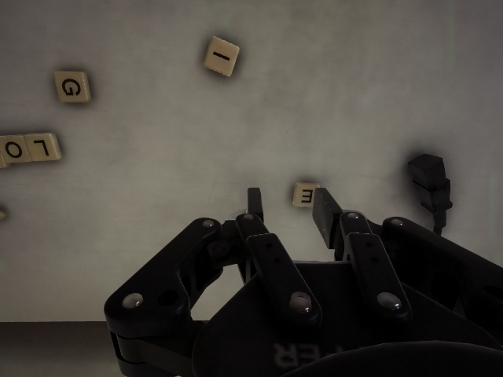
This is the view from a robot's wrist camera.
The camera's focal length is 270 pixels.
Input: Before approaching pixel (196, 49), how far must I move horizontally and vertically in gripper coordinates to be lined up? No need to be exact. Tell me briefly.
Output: Move 6 cm to the left and 9 cm up.
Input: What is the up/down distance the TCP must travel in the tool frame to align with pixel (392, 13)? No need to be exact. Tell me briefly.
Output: Offset is 11 cm up.
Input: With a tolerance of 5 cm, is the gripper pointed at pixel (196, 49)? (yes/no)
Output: No.
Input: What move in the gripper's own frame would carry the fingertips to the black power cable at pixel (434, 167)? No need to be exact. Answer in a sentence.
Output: The move is 11 cm to the right, 2 cm up and 2 cm forward.
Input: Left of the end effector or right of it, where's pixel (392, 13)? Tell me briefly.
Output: For pixel (392, 13), it's right.
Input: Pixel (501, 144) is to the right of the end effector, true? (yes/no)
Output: Yes.
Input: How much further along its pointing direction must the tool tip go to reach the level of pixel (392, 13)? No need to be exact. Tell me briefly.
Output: Close to 5 cm.
